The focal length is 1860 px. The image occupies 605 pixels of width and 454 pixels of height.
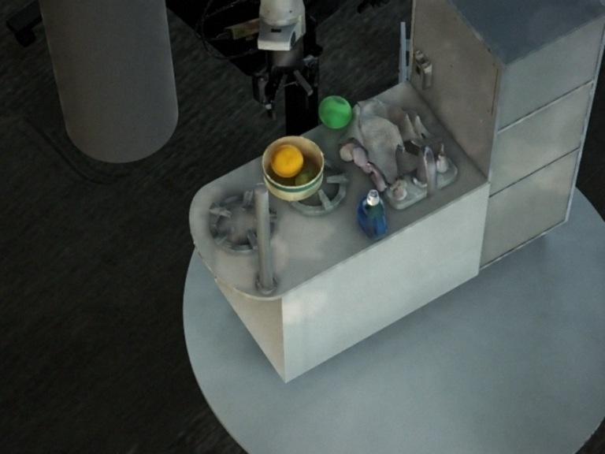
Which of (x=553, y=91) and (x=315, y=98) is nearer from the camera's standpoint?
(x=553, y=91)

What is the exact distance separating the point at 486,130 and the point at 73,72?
154.7 cm

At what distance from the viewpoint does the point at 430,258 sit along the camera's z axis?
12.778 ft

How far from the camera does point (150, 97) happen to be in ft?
7.575

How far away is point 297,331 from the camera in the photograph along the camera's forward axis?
3.803 m

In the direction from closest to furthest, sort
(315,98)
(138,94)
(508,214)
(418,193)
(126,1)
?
(126,1)
(138,94)
(418,193)
(508,214)
(315,98)

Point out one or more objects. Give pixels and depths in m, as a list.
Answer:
- green ball (337,114): 3.792 m
- blue bottle (374,225): 3.653 m
- grey cloth towel (372,118): 3.785 m

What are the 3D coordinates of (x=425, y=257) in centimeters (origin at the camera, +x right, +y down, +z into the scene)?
(25.7, 6.3, 387.9)

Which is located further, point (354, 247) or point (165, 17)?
point (354, 247)

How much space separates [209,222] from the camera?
12.221ft

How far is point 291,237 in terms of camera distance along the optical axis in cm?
370.5

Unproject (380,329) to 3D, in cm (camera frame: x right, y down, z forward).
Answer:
(17.0, 22.1, 402.8)

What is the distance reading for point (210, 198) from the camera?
3.755 m

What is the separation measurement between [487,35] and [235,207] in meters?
0.632

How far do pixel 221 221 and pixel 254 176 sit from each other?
124mm

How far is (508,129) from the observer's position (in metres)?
3.670

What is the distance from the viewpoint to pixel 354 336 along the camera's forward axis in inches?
156.71

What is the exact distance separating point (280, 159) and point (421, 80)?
341 millimetres
